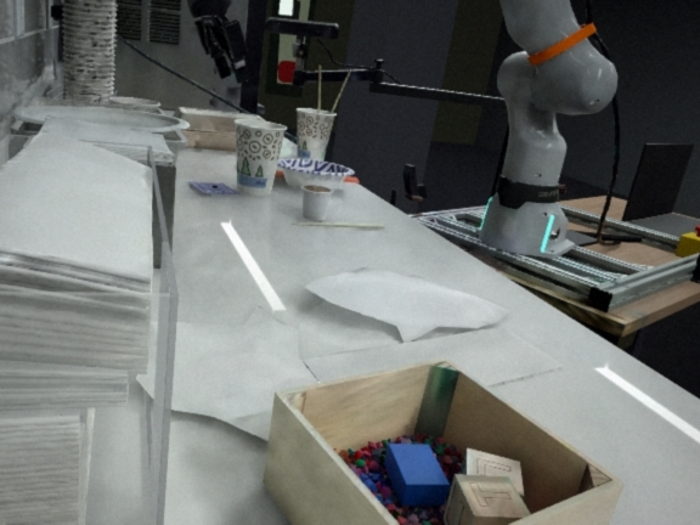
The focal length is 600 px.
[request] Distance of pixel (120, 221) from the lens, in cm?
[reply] 27.9 centimetres
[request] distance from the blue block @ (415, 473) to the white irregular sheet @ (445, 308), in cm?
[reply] 28.9 centimetres
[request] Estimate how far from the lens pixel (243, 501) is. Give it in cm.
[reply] 33.8 centimetres
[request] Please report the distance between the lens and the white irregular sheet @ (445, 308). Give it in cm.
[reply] 61.7 centimetres
